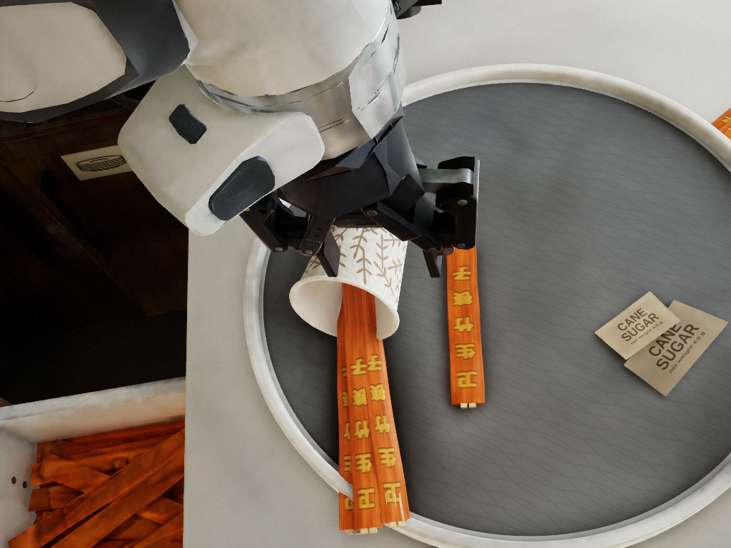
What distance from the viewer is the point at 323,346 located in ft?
1.972

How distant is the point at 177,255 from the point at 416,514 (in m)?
0.959

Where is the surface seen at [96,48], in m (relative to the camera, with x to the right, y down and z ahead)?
(-0.087, -0.073, 0.230)

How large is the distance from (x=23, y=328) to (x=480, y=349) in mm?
1282

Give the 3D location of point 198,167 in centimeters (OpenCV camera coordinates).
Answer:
(-6.7, -4.3, 28.9)

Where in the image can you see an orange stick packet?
(147, 462)

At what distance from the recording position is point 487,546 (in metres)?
0.493

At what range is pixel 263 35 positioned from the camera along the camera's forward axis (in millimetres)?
250

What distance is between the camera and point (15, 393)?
5.400 ft

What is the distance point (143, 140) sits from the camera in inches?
12.03

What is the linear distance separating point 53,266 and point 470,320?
0.962 metres

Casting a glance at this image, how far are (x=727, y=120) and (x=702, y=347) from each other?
0.247 meters

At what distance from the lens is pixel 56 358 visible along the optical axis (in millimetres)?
1674

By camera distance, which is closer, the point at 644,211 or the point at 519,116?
the point at 644,211

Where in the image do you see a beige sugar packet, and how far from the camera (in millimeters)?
[694,336], 552 millimeters

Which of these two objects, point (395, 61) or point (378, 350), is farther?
point (378, 350)

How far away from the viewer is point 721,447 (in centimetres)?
51.2

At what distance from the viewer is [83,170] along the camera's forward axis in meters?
1.129

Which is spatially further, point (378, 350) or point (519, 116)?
point (519, 116)
